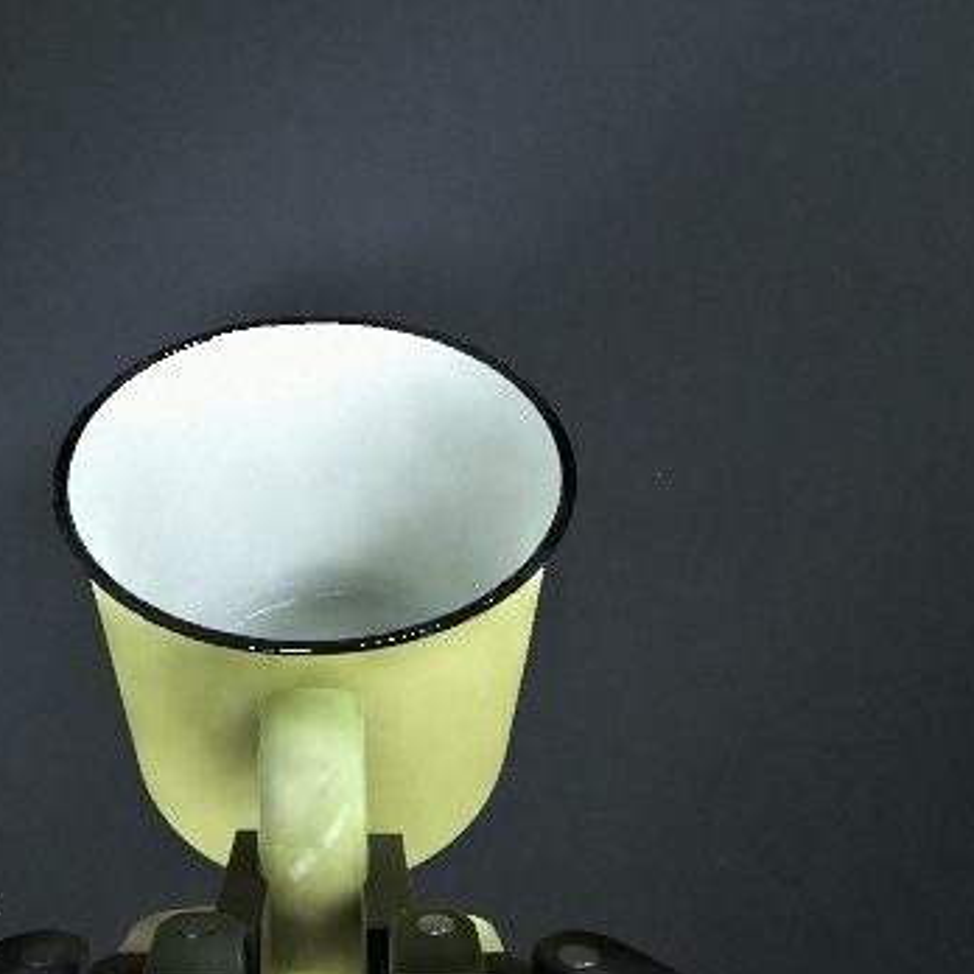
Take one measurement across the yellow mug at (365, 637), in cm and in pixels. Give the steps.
Physical size ≈ 11.7 cm
Edges: (258, 319), (438, 850)
Size in the image = √((438 - 258)² + (850 - 319)²) = 561 px
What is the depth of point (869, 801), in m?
0.297
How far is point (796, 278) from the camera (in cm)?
28.8
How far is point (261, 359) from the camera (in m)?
0.241
